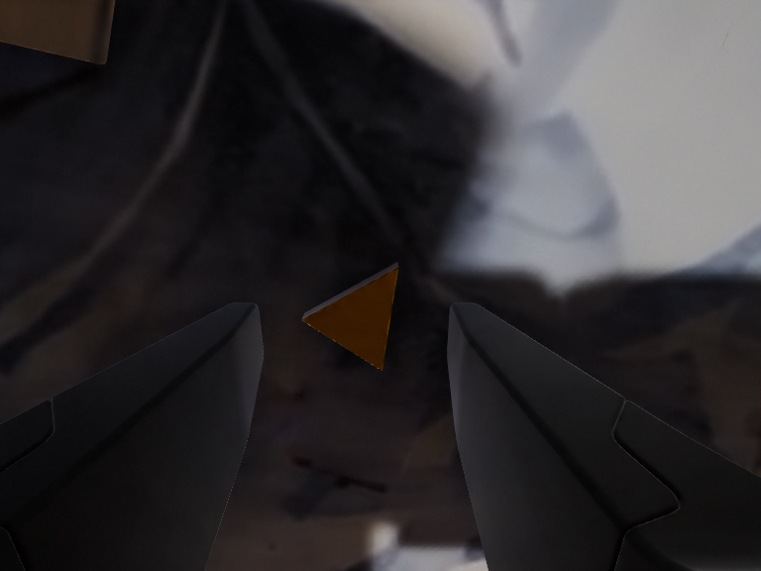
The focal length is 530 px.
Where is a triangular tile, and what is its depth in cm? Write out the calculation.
Pixel: (366, 309)
Edge pixels: (319, 305), (390, 316)
Apparent size = sqrt((390 - 319)^2 + (316 - 305)^2) = 72 px
True size: about 1.3 cm
Depth = focal length * true size / apparent size = 530 * 1.3 / 72 = 9.6 cm
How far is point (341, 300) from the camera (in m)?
0.09
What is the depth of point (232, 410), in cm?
7.0
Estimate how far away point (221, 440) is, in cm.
6.7
